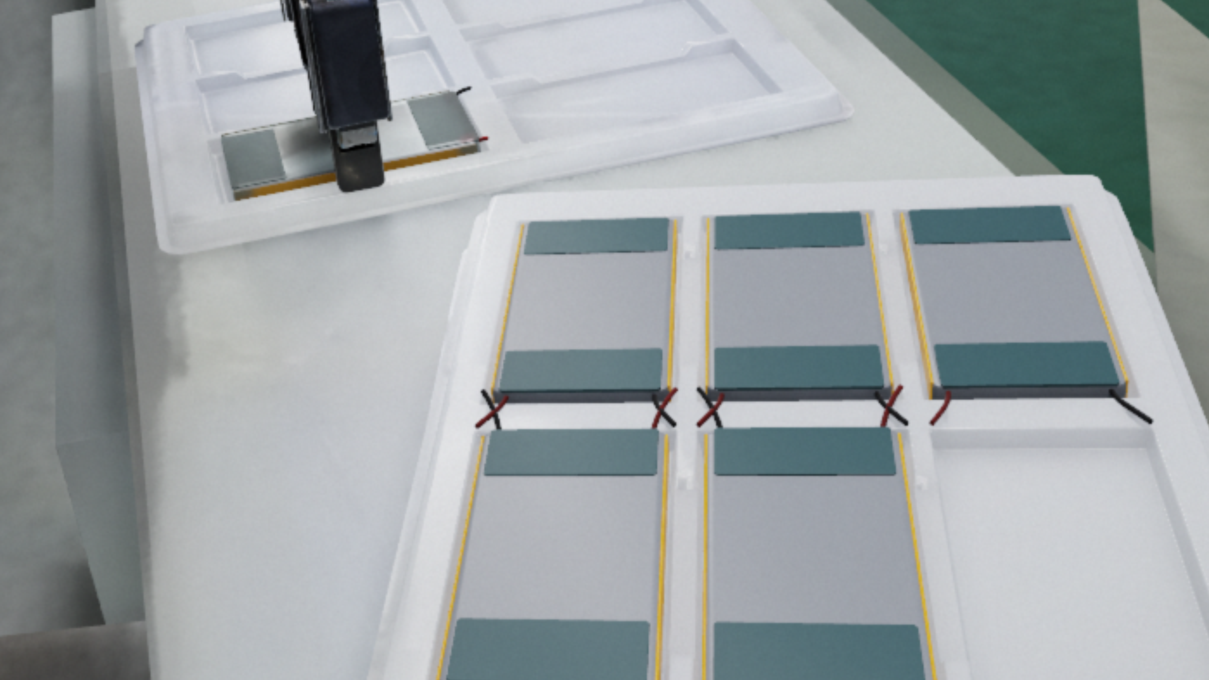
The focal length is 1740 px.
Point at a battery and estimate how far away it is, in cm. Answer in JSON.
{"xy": [834, 647], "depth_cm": 49.3}
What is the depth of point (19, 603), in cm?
174.6
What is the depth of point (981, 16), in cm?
90.7
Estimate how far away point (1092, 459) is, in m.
0.566
